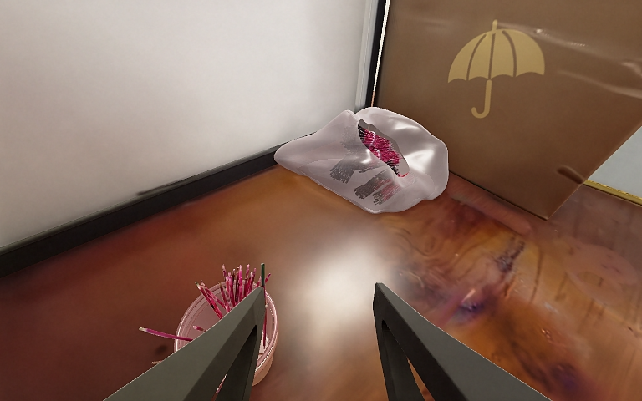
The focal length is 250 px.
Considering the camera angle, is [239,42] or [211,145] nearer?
[239,42]

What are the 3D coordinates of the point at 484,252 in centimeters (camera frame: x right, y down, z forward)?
(19.8, 6.3, 30.3)

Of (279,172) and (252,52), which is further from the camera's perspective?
(279,172)

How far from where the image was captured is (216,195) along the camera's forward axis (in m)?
0.366

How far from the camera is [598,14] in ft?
0.755

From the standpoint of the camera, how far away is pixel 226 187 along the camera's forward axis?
14.91 inches

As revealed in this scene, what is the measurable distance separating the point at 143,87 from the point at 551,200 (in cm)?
50.4

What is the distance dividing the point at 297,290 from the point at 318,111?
0.295m

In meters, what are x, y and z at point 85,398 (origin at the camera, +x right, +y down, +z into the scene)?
(-0.188, 0.158, 0.200)

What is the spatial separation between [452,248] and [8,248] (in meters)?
0.494

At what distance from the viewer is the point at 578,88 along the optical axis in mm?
262

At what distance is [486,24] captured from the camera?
0.967ft

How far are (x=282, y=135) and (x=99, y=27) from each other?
23.5 centimetres

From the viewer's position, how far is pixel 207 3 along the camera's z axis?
25.8 cm

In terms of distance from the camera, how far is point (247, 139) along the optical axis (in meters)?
0.376

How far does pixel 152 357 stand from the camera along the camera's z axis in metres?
0.220

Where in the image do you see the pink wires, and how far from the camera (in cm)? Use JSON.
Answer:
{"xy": [211, 296], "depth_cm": 17.0}

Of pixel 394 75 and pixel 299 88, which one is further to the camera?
pixel 394 75
